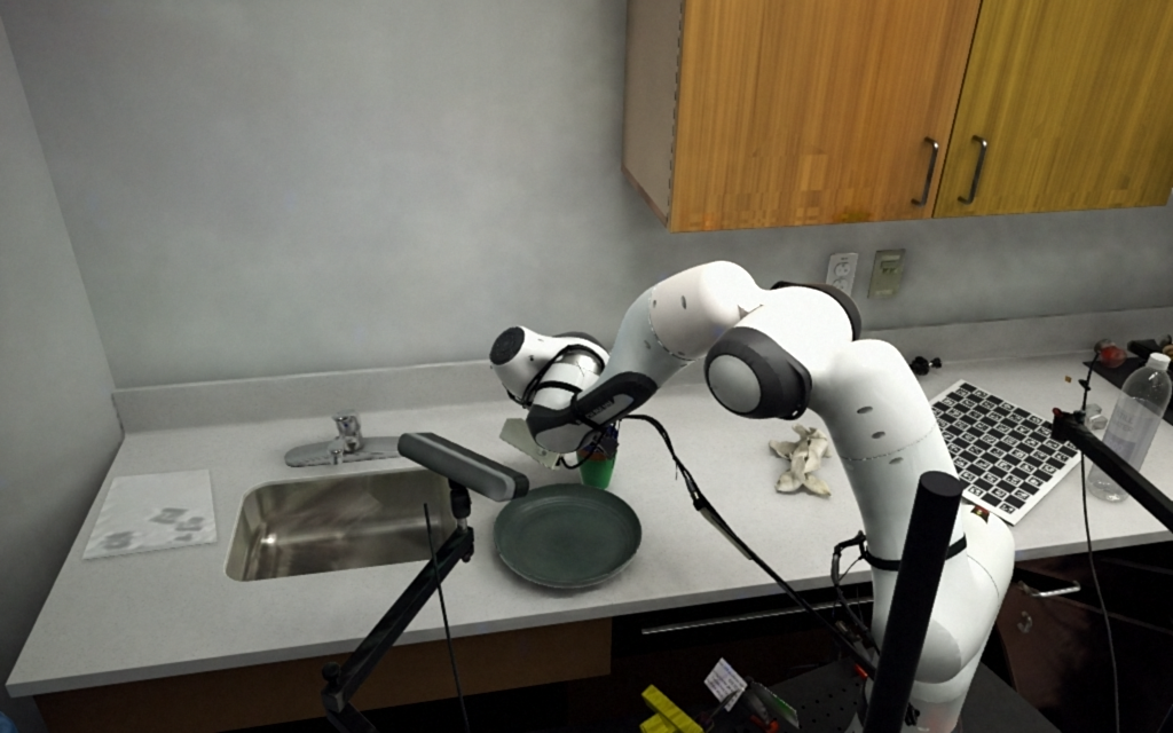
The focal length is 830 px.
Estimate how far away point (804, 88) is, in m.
1.255
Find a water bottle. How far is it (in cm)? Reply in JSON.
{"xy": [1123, 432], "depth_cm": 147.6}
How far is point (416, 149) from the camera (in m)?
1.532
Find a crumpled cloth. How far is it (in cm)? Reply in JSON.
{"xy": [810, 457], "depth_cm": 155.4}
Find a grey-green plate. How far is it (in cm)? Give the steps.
Location: (606, 537)
Endpoints: (494, 535), (641, 535)
Size in the image = 641 - 494 = 147 px
Actual size: about 24.9 cm
Depth = focal length * actual size / size in the image = 830 * 24.9 / 147 = 140.6 cm
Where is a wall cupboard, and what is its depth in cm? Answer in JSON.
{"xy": [645, 100], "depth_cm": 140.7}
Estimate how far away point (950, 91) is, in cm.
130.2
